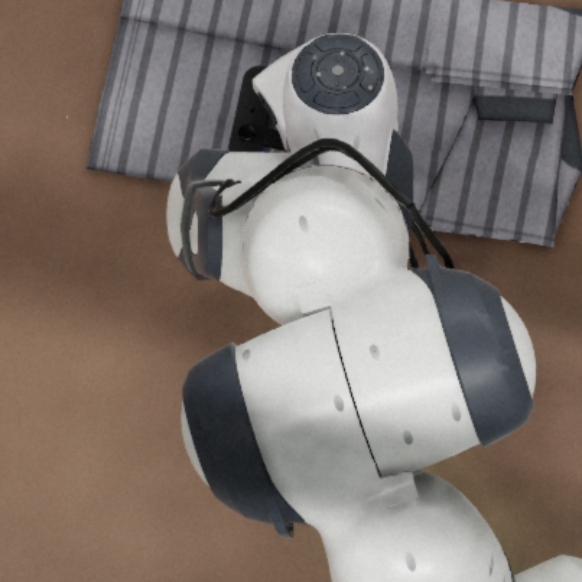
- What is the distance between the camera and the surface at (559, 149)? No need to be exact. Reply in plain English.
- About 2.3 m.
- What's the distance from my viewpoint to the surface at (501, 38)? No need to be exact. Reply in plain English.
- About 2.3 m from the camera.
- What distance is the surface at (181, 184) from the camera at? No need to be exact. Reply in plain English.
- 2.0 m, roughly.
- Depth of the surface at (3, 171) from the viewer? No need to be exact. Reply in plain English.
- It's roughly 2.3 m from the lens.
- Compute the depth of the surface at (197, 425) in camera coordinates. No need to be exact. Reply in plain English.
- It's 1.6 m away.
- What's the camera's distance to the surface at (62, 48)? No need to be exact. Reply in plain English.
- I'd estimate 2.4 m.
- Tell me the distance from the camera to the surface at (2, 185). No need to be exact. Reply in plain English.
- About 2.3 m from the camera.
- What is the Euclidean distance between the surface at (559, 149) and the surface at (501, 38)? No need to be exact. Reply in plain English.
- About 0.1 m.
